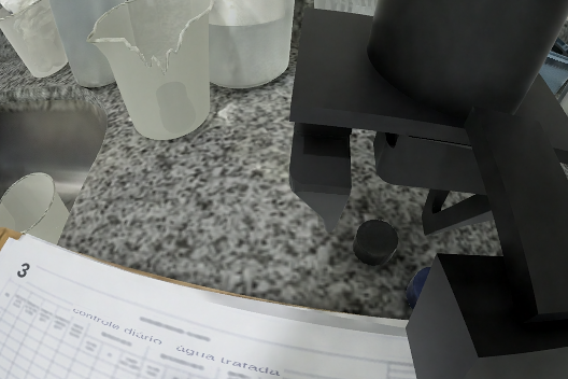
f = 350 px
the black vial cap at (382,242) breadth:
2.3 cm
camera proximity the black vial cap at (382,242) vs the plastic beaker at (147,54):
the black vial cap
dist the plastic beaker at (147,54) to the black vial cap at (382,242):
22.4 cm
